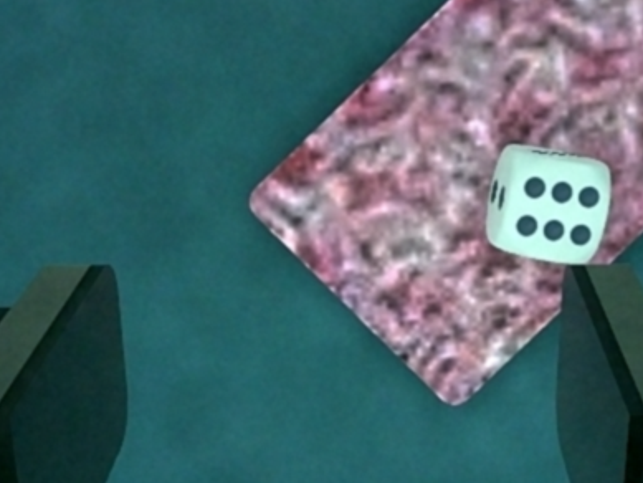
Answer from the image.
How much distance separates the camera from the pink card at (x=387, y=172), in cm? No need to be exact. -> 22 centimeters, roughly.
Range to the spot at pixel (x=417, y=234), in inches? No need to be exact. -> Maybe 9 inches.
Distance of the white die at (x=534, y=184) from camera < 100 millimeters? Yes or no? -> No
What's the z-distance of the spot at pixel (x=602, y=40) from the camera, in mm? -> 213 millimeters.
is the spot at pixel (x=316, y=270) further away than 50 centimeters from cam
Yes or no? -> No
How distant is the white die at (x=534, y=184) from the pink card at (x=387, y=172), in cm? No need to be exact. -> That's roughly 3 centimeters.
